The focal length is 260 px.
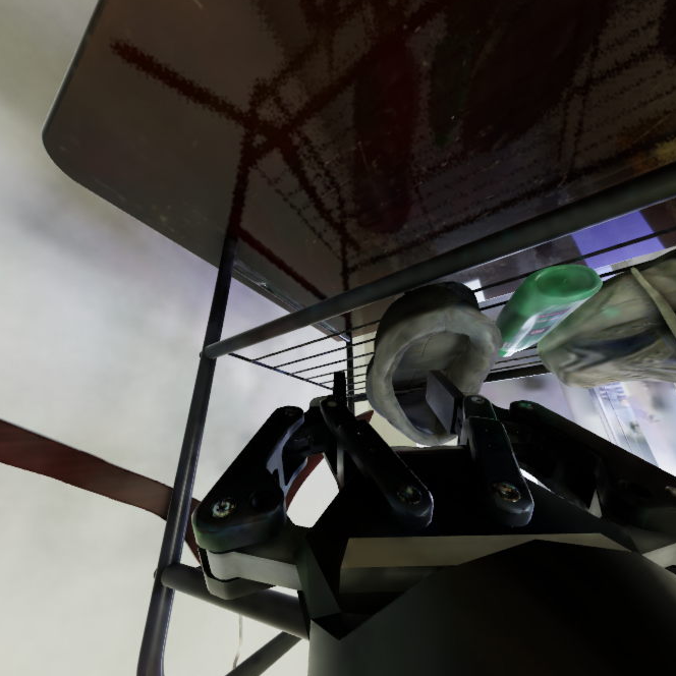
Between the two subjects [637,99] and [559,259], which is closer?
[637,99]

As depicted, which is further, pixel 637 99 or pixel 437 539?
pixel 637 99

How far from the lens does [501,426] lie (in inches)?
3.64

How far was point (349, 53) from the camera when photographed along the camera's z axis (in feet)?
0.580

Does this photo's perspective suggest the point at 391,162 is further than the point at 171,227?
No

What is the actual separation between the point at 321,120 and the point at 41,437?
0.303 m

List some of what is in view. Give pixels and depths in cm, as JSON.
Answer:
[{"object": "green container", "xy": [551, 294], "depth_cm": 14.9}, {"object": "wooden hanger", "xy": [60, 461], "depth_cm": 17.5}]

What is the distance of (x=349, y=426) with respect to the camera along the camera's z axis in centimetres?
9.5

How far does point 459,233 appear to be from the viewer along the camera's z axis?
31.7 centimetres

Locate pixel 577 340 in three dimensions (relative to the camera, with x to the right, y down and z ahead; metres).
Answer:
(0.170, 0.003, 0.182)

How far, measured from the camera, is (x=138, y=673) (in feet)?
0.524

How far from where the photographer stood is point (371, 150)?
0.230 m

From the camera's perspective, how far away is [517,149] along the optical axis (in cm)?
23.2

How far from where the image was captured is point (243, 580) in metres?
0.068

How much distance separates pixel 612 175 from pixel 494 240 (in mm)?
248

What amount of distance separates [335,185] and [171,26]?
143 millimetres

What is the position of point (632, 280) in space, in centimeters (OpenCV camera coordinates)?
(17.2, -3.3, 15.2)

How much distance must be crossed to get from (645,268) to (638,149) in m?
0.179
